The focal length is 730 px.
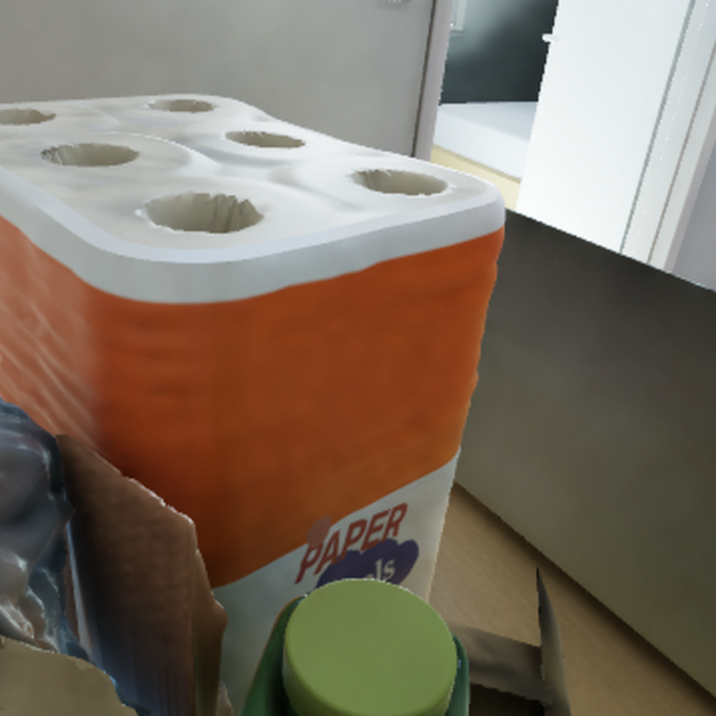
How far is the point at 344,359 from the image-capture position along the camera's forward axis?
309mm

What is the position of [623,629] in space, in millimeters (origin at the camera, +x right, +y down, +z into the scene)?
(179, 184, 518)

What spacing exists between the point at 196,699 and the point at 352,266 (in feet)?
0.581

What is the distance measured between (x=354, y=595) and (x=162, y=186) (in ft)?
0.615

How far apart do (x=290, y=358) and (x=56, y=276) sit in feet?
0.315

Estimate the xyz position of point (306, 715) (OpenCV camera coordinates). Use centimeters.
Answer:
(-1.7, 11.1, 23.1)

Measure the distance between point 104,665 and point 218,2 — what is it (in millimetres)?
1163

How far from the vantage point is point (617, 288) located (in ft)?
1.603

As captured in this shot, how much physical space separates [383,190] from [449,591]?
0.297 metres

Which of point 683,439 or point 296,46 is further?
point 296,46

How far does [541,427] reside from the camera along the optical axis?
0.546m

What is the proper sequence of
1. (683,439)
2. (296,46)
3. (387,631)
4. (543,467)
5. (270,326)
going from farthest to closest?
(296,46) > (543,467) > (683,439) > (270,326) > (387,631)

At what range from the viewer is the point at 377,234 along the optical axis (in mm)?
295

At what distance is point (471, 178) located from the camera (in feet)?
1.248

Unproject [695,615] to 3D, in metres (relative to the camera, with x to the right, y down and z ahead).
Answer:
(0.205, 0.157, 0.469)

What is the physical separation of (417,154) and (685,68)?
3.030ft

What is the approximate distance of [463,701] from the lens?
252 mm

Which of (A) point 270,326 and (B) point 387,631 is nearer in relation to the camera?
(B) point 387,631

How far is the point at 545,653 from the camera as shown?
34.5 cm

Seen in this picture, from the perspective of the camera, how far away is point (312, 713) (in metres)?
0.228

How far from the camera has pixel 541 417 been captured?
0.545m

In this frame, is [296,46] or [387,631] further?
[296,46]

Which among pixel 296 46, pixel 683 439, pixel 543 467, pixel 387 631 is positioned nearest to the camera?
pixel 387 631
